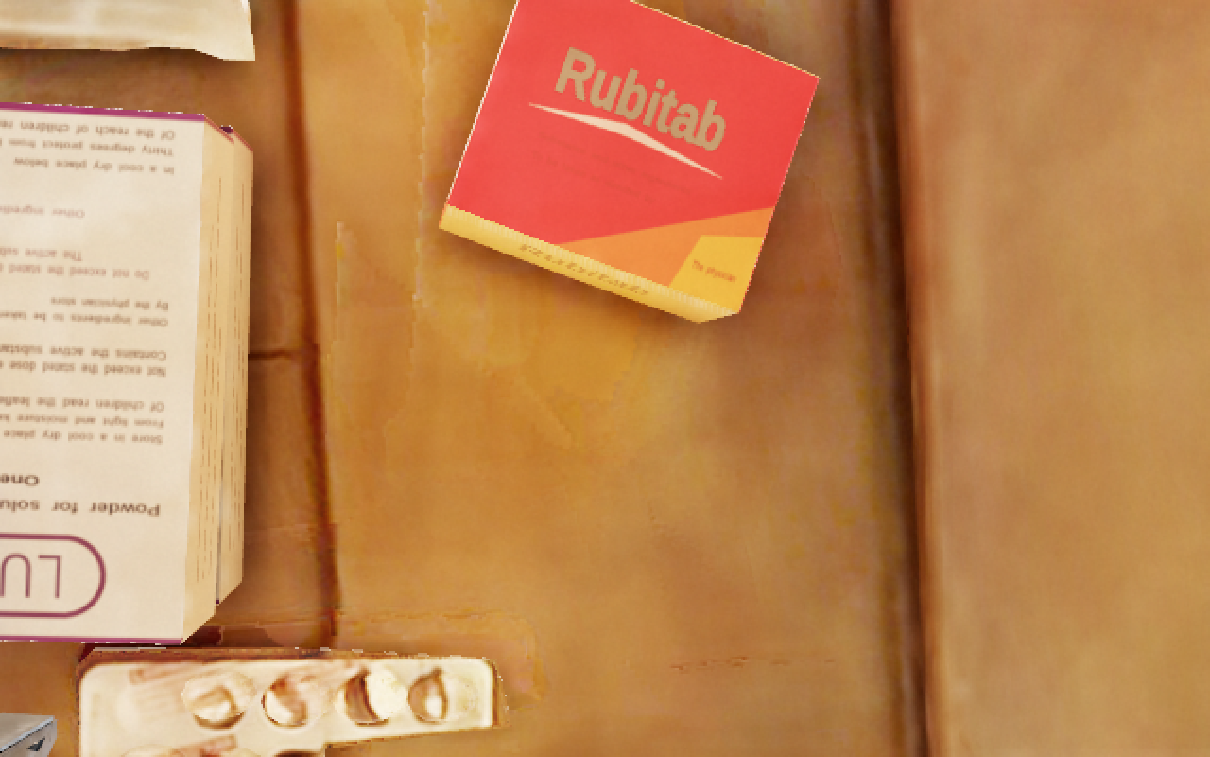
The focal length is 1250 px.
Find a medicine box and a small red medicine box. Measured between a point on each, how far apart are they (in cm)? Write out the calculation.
Medicine box: pixel (241, 318), depth ≈ 27.4 cm
Small red medicine box: pixel (592, 169), depth ≈ 26.1 cm
Difference across the image ≈ 8.3 cm
Depth difference = 27.4 - 26.1 = 1.3 cm
Total distance = sqrt(difference across the image^2 + depth difference^2) = sqrt(8.3^2 + 1.3^2) = 8.4 cm
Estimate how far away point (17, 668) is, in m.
0.280
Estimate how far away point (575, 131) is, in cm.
26.0
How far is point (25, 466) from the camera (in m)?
0.229
